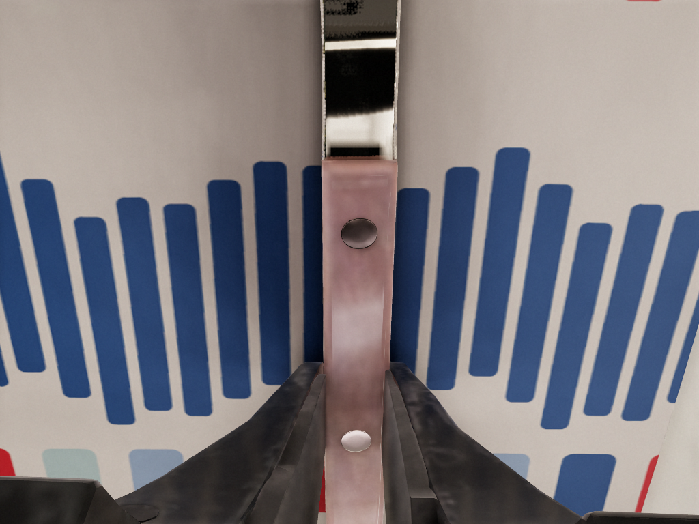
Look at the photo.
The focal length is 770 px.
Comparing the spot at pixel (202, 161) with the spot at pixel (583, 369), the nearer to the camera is the spot at pixel (202, 161).
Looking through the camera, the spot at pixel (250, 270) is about 141 mm away.
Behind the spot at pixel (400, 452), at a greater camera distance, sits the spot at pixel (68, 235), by 39 mm.
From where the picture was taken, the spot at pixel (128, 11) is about 118 mm away.
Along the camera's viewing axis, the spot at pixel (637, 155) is 128 mm out.
